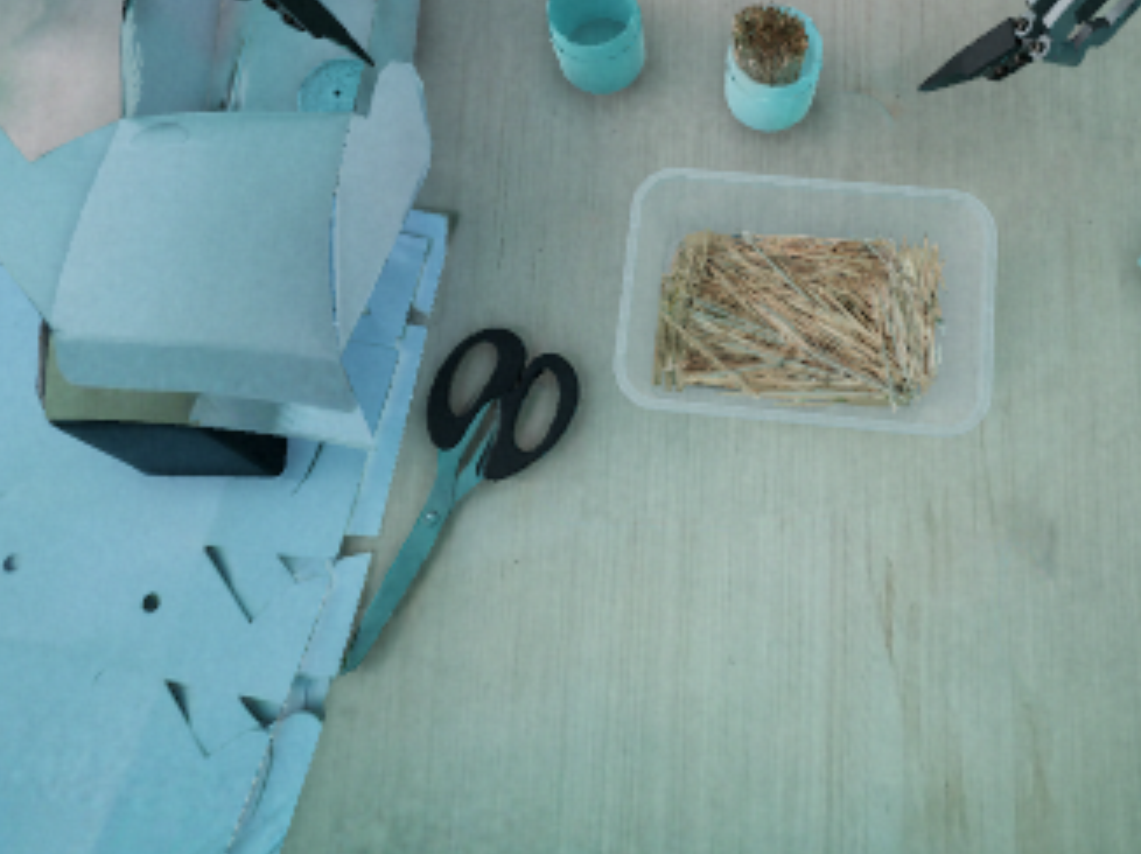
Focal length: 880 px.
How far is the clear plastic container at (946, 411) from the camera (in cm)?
42.5
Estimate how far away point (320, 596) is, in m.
0.47
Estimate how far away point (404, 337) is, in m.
0.50
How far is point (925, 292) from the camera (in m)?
0.47
